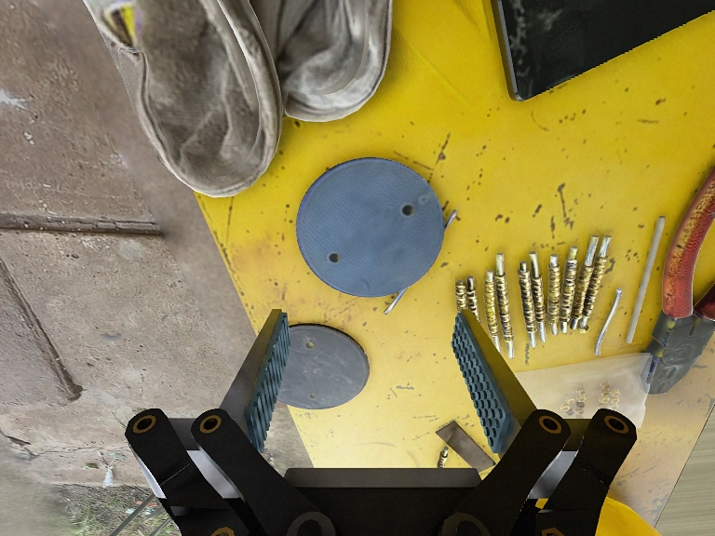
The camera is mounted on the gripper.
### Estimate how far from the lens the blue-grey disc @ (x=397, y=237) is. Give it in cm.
approximately 19.0 cm

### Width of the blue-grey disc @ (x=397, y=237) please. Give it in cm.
approximately 8.7 cm

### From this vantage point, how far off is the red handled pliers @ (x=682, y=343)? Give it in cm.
approximately 22.1 cm

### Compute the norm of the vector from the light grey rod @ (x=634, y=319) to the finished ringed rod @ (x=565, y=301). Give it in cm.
approximately 5.7 cm

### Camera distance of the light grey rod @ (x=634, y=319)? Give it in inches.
approximately 8.7 in

